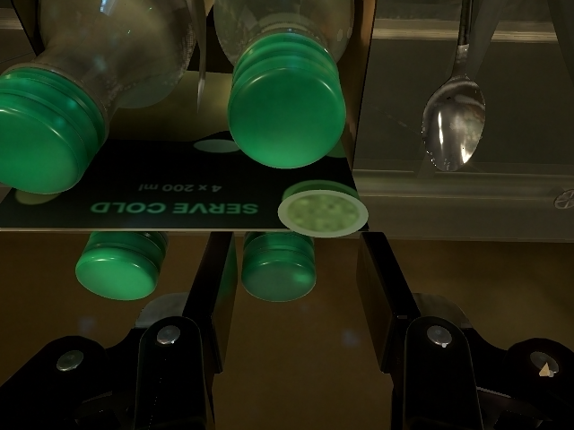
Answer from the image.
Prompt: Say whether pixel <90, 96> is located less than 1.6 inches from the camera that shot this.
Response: Nope

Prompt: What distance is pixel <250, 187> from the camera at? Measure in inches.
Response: 4.4 inches

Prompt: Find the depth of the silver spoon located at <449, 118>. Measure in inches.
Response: 10.1 inches

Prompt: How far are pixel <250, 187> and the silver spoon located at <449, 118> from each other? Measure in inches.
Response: 8.0 inches

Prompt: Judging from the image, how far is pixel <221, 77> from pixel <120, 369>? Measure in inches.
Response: 5.3 inches

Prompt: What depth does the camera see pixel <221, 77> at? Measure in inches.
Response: 6.5 inches

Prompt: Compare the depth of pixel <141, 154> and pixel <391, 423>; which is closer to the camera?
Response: Pixel <391, 423>

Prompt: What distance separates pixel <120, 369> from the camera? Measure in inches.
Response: 2.9 inches

